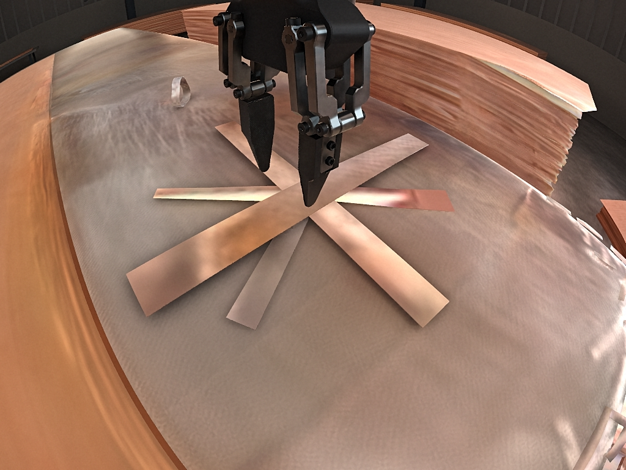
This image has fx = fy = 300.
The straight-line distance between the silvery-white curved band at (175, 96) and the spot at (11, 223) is 0.27 m.
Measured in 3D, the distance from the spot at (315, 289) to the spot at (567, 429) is 0.21 m.
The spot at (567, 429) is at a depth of 0.12 m.
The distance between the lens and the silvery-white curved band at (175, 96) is 0.36 m.
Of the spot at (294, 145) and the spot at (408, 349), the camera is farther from the spot at (294, 145).
